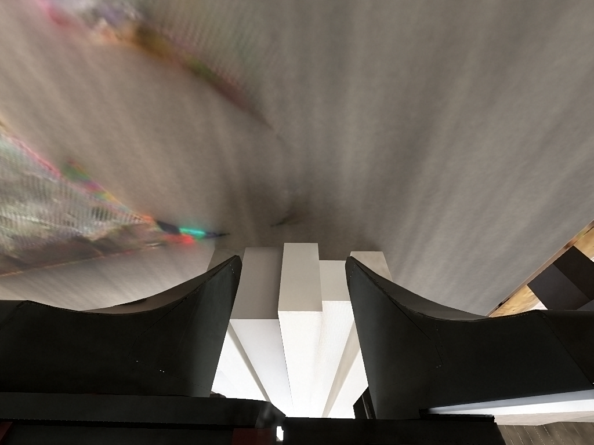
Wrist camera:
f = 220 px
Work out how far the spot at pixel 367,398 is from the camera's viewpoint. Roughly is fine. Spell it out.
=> Thirty centimetres
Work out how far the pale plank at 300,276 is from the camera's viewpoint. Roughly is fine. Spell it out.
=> Fourteen centimetres
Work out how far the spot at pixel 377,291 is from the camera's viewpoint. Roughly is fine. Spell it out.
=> Nine centimetres
